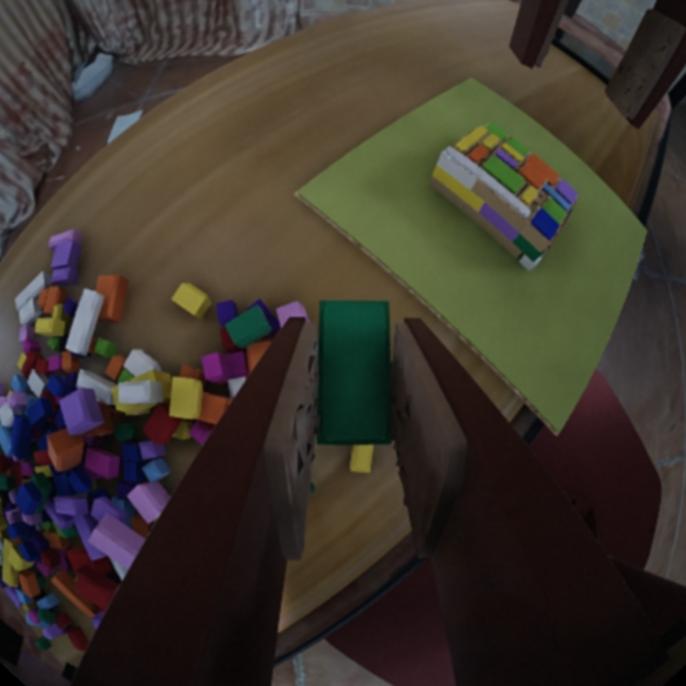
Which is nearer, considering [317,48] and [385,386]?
[385,386]

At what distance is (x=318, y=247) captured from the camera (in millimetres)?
160

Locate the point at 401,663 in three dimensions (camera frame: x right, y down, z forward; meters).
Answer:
(0.083, 0.466, 0.312)

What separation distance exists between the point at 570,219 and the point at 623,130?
20.5 centimetres

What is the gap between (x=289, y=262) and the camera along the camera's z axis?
0.518 feet

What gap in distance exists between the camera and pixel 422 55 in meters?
0.200

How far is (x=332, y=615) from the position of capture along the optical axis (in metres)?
0.139

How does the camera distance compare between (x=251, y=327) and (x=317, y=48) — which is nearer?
(x=251, y=327)

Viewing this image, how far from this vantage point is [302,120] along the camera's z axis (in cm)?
17.8

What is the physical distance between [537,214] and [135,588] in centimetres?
17.9

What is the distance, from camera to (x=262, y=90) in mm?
185

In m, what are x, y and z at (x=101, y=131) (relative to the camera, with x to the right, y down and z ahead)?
(-0.856, -0.732, 0.763)

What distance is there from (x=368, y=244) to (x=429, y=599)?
44.3 cm

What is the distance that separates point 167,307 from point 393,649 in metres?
0.506

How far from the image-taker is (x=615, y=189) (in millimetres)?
180

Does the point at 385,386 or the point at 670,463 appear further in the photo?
the point at 670,463

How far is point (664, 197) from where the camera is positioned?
2.605 feet
